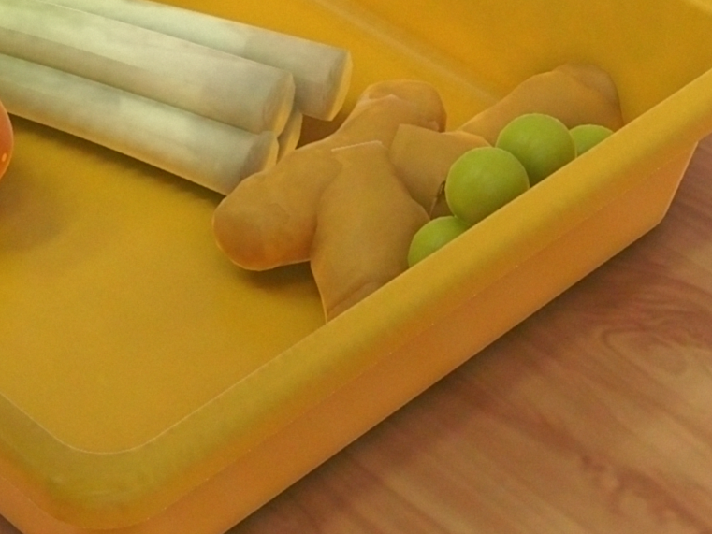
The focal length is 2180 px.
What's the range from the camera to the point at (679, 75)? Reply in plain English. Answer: It's roughly 61.1 cm from the lens.
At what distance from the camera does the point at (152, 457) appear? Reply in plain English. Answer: Depth: 46.2 cm.
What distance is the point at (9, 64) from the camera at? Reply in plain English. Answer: About 63.1 cm from the camera.
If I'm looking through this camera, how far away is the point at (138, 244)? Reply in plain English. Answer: Depth: 60.7 cm.
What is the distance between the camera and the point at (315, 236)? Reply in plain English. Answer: Its depth is about 58.5 cm.
